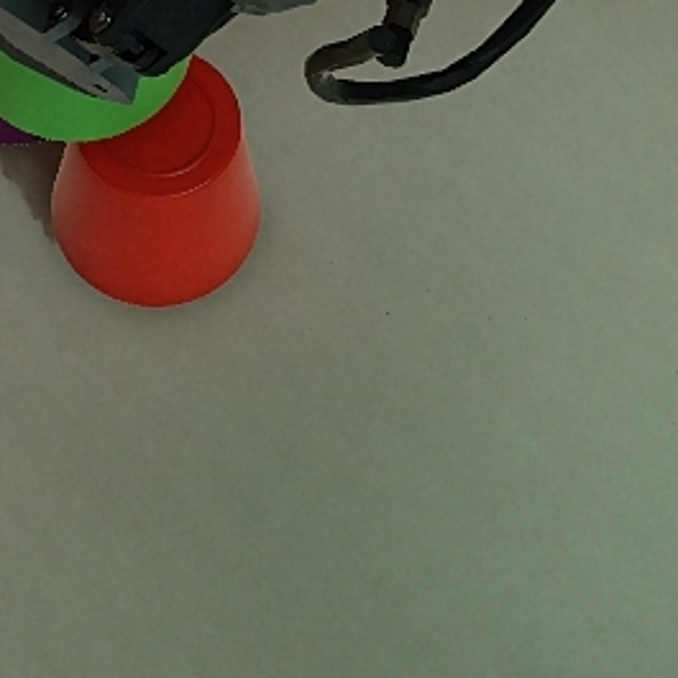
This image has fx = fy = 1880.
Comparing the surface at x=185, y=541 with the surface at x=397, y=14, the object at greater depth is the surface at x=185, y=541.
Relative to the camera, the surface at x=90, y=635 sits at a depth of 25in.
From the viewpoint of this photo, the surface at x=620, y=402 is 26in away.
